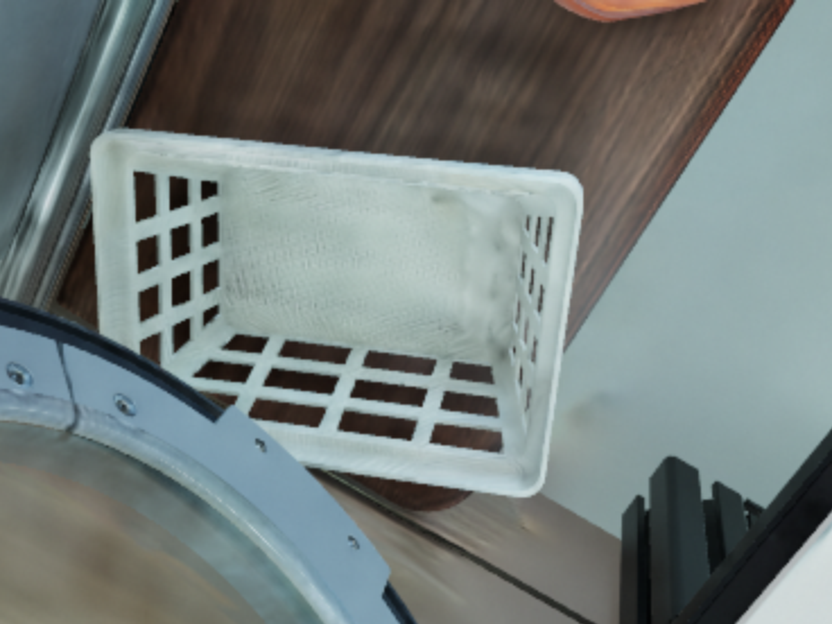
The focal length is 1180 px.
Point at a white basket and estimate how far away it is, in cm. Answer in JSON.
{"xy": [299, 281], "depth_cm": 42.2}
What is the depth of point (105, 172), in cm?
35.8
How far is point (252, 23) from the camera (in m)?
0.390
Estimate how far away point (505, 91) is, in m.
0.384
